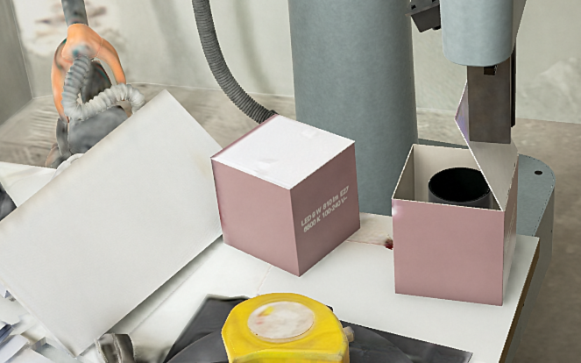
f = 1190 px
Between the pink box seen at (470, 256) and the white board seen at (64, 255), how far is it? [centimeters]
about 32.2 cm
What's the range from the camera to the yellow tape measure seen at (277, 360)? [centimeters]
about 83.0 cm
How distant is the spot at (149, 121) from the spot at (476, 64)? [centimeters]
about 39.1 cm
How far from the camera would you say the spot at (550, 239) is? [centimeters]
about 186.4 cm
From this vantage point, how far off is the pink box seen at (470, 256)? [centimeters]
about 92.6 cm
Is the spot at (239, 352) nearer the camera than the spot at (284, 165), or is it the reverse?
the spot at (239, 352)
